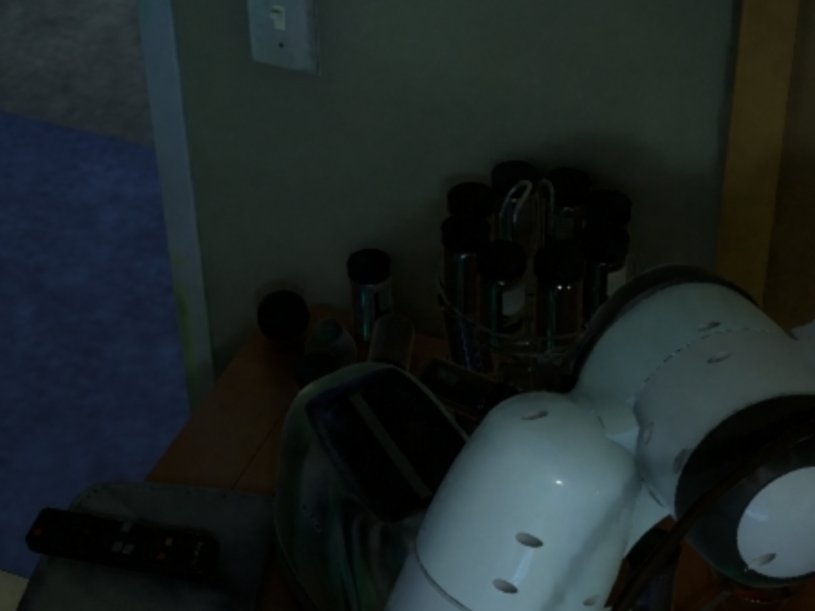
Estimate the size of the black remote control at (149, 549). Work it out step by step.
Actual span ≈ 17.5 cm
Edges: (29, 528), (217, 562)
Span in the image = √((217 - 29)² + (562 - 528)²) = 191 px
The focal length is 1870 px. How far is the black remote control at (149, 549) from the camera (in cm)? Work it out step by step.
Depth = focal length × actual span / span in the image = 1870 × 17.5 / 191 = 171.3 cm
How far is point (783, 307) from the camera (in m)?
1.567
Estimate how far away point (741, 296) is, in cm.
105.3
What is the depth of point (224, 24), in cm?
175.8
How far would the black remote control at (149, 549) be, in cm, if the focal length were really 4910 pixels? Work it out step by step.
Depth = focal length × actual span / span in the image = 4910 × 17.5 / 191 = 449.9 cm
